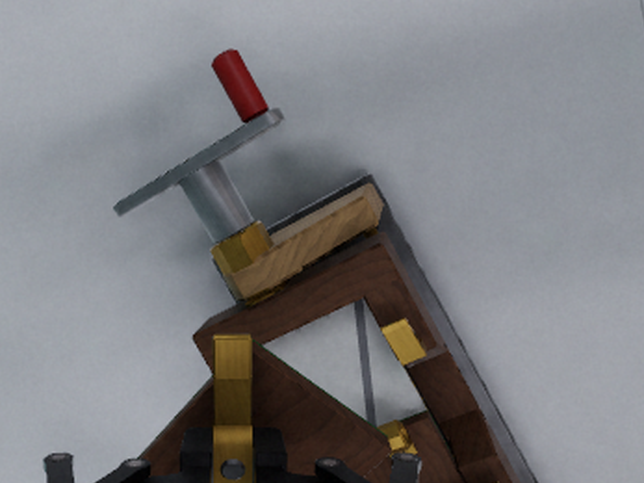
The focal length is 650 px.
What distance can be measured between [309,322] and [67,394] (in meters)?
0.195

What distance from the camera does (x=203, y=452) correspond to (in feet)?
0.518

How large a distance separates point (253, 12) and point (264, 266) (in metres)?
0.134

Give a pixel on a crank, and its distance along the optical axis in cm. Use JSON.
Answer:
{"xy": [212, 181], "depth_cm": 25.9}

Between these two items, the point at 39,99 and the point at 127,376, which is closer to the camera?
the point at 39,99

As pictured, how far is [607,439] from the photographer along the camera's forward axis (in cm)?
33.8

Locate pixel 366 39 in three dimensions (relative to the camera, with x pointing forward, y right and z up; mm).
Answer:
(313, 19, 94)

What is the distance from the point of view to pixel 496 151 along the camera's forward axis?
0.316m

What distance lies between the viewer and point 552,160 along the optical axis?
0.314 m

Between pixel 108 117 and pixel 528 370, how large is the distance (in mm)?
250

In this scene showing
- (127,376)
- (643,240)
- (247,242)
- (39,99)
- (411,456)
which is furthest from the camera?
(127,376)

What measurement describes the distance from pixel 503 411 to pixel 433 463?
0.287 feet

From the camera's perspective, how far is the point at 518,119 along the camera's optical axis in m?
0.312

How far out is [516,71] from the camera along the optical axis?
1.011 ft

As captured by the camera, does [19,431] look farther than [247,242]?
Yes

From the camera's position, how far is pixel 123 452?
378 mm

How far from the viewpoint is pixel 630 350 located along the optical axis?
327 mm

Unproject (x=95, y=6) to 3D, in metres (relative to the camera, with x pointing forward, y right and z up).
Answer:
(0.325, -0.116, 0.120)
